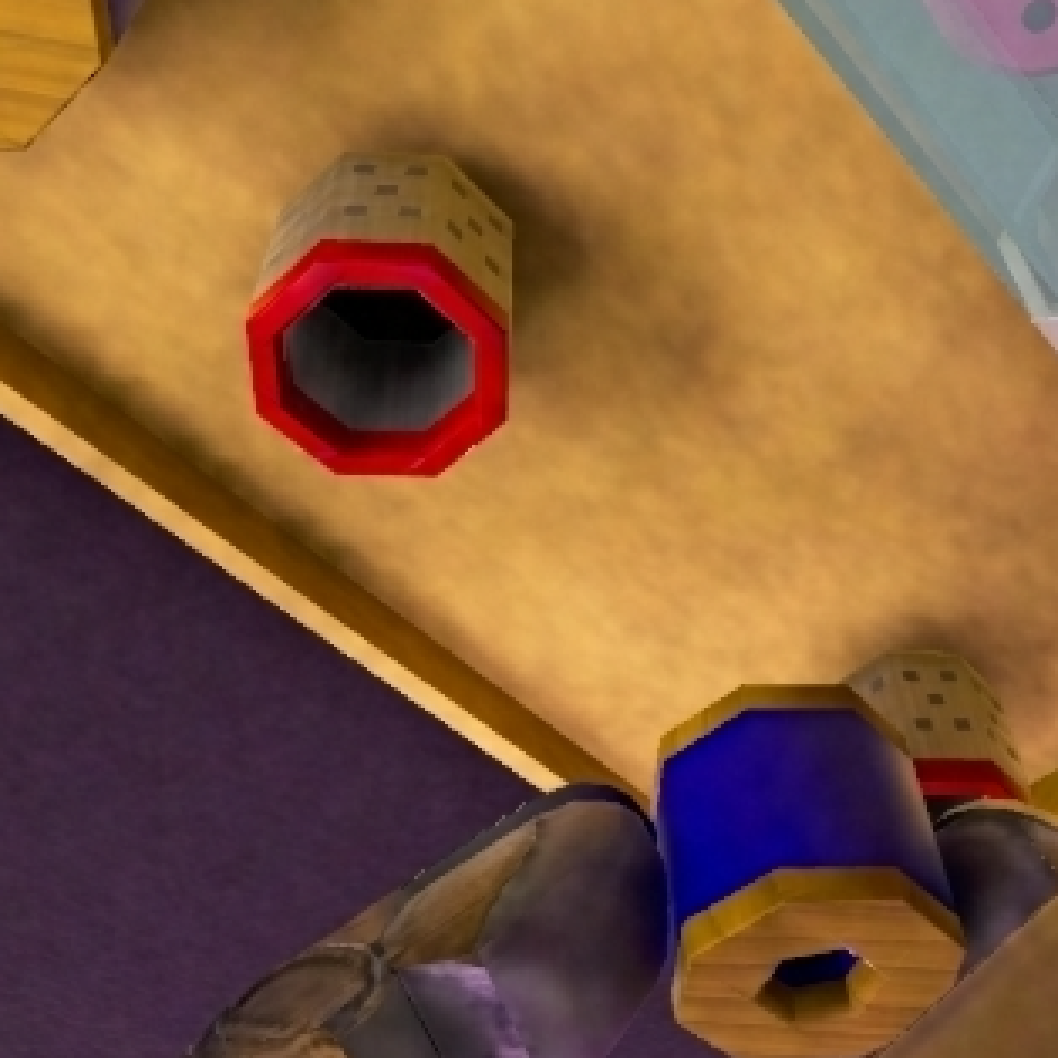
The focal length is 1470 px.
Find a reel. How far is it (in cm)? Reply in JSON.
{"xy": [756, 860], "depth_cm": 10.7}
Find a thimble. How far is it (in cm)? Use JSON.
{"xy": [422, 335], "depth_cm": 12.6}
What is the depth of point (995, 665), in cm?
16.4
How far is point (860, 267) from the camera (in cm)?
13.1
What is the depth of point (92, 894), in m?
0.19
